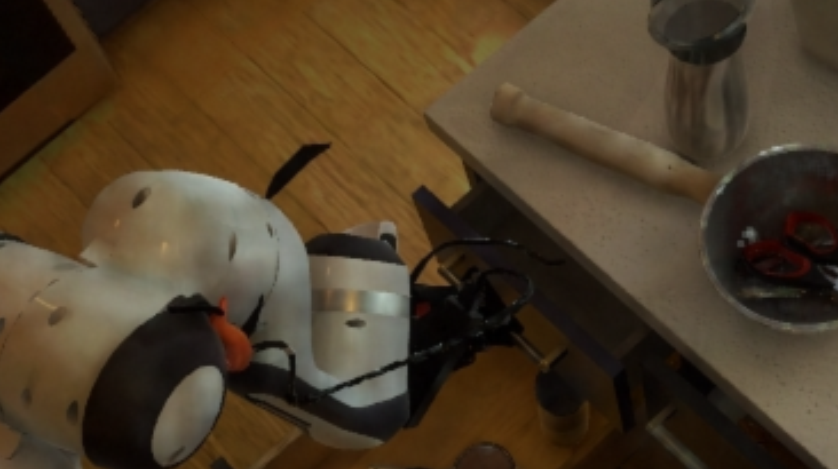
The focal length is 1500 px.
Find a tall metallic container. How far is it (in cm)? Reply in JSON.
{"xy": [717, 97], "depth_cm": 142.7}
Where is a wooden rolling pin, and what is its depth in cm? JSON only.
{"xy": [637, 163], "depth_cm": 149.0}
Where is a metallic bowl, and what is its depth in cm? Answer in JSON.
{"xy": [761, 209], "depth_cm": 146.8}
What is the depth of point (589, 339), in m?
1.502
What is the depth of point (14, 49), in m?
2.506
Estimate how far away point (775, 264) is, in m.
1.443
